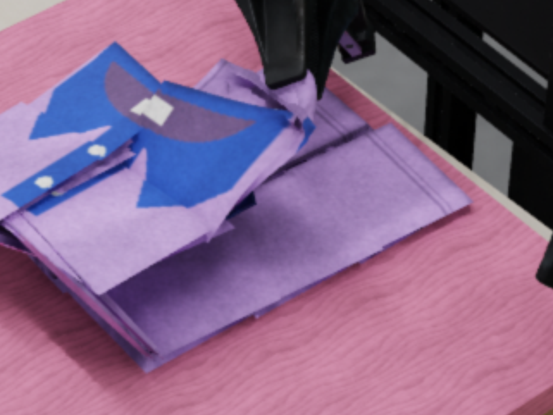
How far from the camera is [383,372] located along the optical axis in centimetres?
123.5

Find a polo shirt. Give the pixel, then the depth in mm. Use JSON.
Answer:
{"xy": [85, 162], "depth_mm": 1241}

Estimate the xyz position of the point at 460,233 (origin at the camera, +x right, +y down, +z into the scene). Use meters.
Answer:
(0.103, 0.014, 1.310)

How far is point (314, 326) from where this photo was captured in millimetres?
1259

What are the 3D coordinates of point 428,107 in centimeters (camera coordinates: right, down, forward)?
(12.3, -8.1, 189.3)

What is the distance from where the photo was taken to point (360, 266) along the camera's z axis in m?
1.291

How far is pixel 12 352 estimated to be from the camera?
1245 millimetres

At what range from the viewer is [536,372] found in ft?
4.052

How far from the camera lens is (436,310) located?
4.158 feet

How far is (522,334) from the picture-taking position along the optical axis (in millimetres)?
1255

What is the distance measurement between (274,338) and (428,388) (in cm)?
8.8

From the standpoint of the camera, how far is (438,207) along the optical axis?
4.308ft
